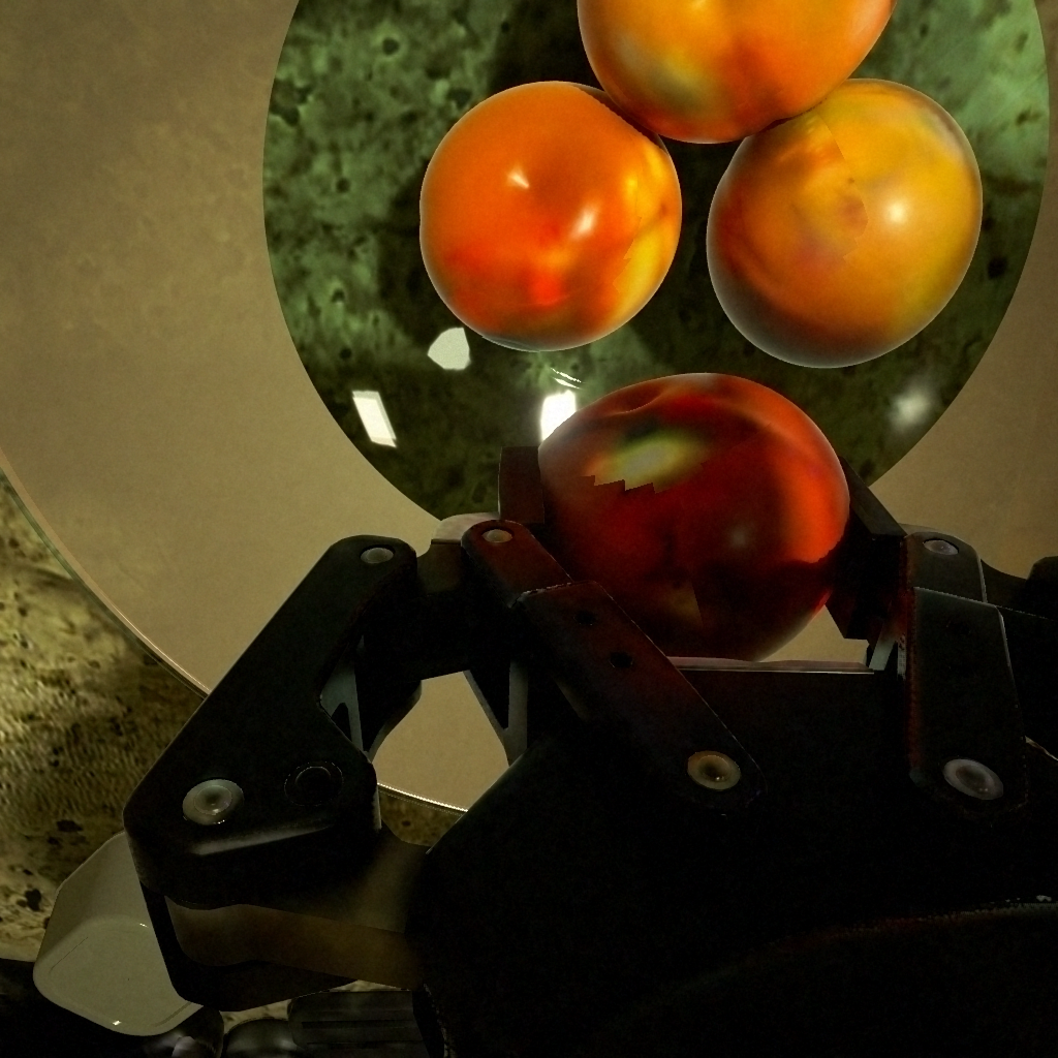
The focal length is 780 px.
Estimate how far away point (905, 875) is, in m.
0.07
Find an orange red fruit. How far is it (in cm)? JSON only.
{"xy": [562, 250], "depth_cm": 16.7}
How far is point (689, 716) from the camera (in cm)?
8.2
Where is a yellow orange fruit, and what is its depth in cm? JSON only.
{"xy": [880, 160], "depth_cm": 15.8}
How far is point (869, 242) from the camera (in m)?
0.16
